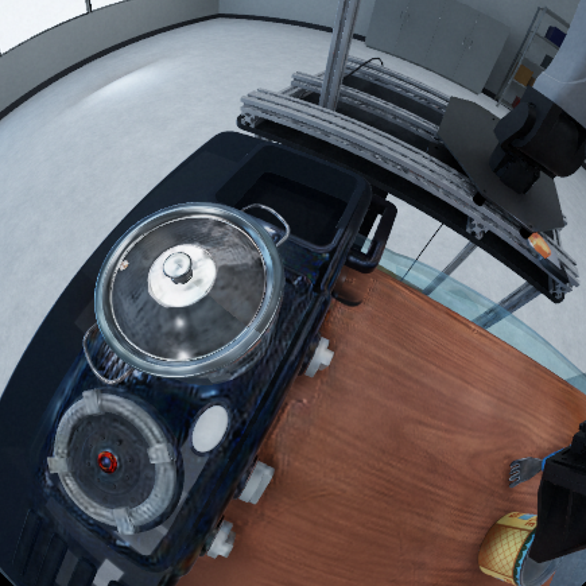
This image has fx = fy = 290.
- sensor-to-stove knob at (251, 492) distance (inches): 5.3
- the pot lid at (179, 260) depth (from camera) (inches): 4.9
- point-to-point distance the fork at (534, 466)–the stove knob at (251, 492) (inches): 10.2
- the white stove button at (204, 429) distance from viewpoint (inches): 5.4
